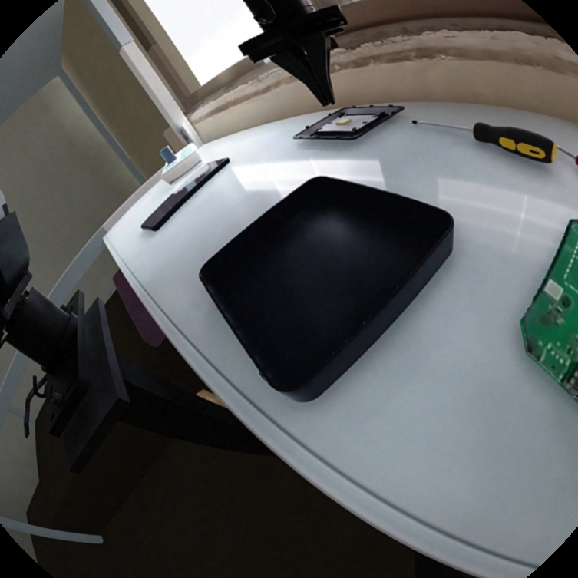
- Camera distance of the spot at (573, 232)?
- 7.2 centimetres
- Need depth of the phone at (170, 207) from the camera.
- 32.3 centimetres
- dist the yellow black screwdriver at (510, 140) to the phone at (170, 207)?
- 39.0 centimetres
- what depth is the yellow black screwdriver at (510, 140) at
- 11.6 centimetres
